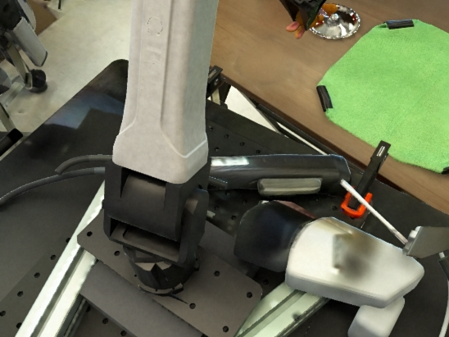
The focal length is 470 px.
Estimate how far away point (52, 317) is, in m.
0.472
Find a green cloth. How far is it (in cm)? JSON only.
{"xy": [382, 83], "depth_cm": 77.1}
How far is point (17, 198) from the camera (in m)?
0.609
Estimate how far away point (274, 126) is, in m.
1.500
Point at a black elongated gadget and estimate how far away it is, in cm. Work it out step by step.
Pixel: (286, 179)
Edge pixels: (279, 195), (280, 154)
Apparent span = √((280 - 279)² + (195 - 154)²) = 41 px
Physical span ≈ 4.9 cm
Distance from the camera = focal length · physical span / apparent span = 470 · 4.9 / 41 = 56.2 cm
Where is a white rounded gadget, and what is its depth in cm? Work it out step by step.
Pixel: (324, 261)
Edge pixels: (267, 202), (404, 300)
Apparent span = √((404 - 267)² + (300 - 202)²) = 168 px
Physical span ≈ 17.2 cm
Distance from the camera = focal length · physical span / apparent span = 470 · 17.2 / 168 = 48.1 cm
